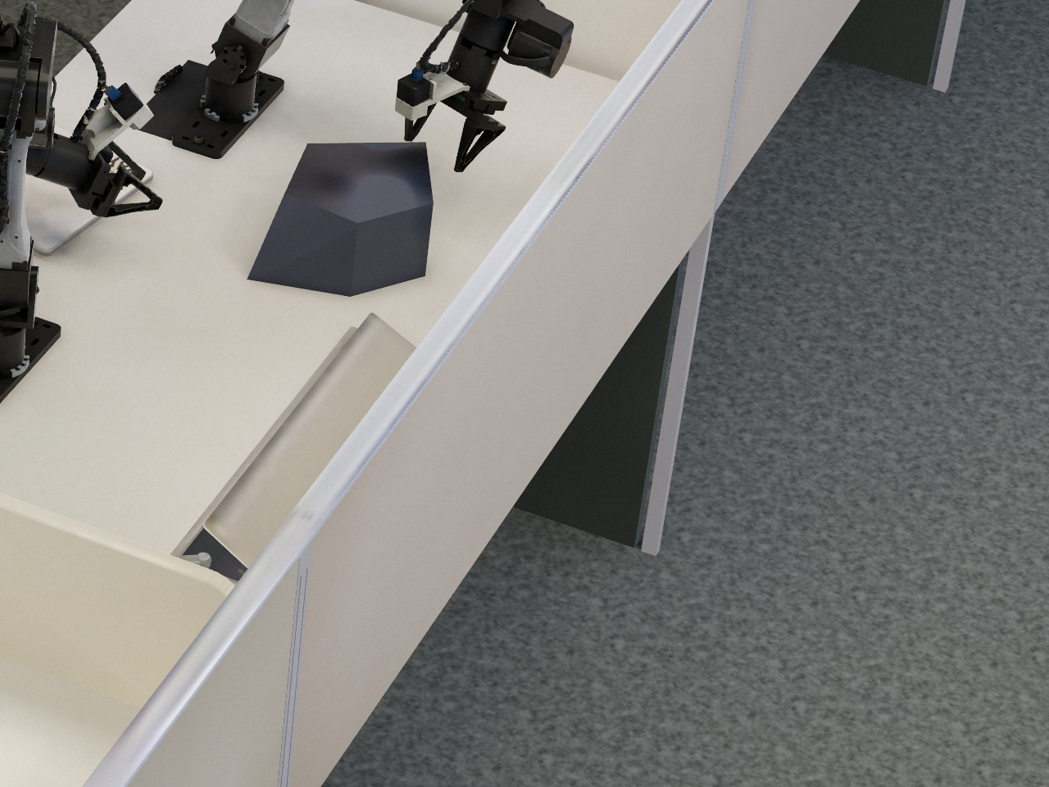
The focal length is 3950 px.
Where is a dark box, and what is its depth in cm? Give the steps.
Position in the image: (364, 234)
Edge pixels: (278, 207), (430, 224)
Apparent span = √((430 − 278)² + (224 − 207)²) = 153 px
Actual span ≈ 18.4 cm
Depth = focal length × actual span / apparent span = 3950 × 18.4 / 153 = 475.0 cm
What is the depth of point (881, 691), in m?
5.429
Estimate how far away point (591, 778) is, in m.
5.226
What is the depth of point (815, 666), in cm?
545.7
